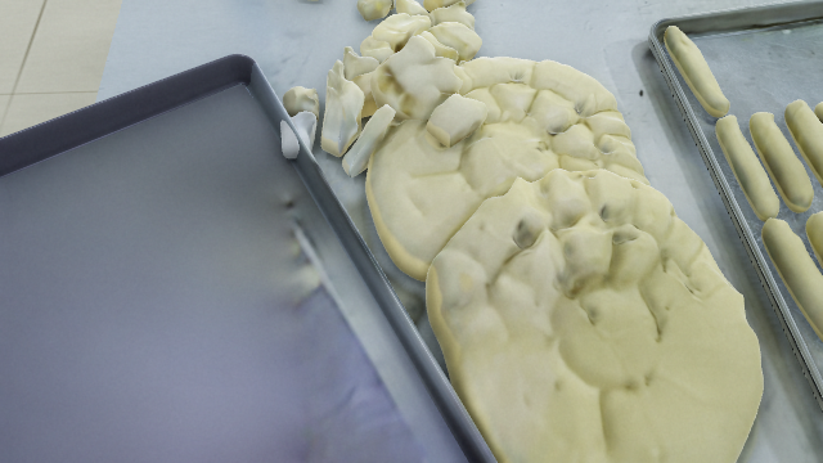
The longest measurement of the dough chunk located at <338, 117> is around 9.4 centimeters.
